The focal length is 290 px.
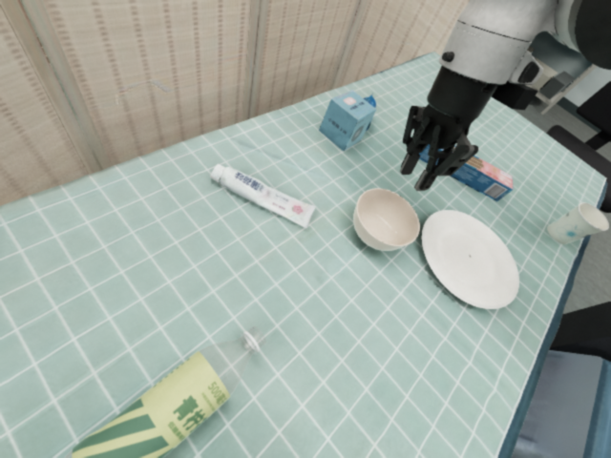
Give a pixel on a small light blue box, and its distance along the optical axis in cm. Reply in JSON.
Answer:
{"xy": [352, 112], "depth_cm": 58.2}

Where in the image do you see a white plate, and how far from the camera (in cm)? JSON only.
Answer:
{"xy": [462, 265], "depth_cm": 55.2}

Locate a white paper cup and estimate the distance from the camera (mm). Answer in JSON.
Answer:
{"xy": [578, 226], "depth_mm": 624}

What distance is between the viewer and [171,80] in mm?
731

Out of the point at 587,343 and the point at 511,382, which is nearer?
the point at 511,382

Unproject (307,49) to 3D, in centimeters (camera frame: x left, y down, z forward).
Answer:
(-0.8, -62.4, 101.2)

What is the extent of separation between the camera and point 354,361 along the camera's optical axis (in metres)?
0.411

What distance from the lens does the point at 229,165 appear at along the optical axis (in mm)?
533

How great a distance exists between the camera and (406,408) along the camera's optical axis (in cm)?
39.7

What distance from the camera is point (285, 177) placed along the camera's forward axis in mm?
555

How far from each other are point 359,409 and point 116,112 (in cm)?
79.7

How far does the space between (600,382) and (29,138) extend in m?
1.230

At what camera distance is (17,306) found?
0.342 meters

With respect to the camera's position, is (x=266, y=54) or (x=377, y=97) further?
(x=266, y=54)

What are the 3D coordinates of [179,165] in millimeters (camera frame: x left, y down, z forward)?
(217, -110, 504)

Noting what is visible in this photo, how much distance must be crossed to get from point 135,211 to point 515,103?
552mm

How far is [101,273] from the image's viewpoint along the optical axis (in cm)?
38.4

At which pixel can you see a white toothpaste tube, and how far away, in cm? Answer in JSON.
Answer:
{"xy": [275, 202], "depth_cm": 50.3}

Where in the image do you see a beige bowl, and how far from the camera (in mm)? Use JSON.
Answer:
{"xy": [390, 212], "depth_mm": 552}

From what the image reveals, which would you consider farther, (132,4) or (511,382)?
(132,4)

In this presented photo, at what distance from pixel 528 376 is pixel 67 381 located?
25.37 inches

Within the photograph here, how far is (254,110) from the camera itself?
101.4 cm
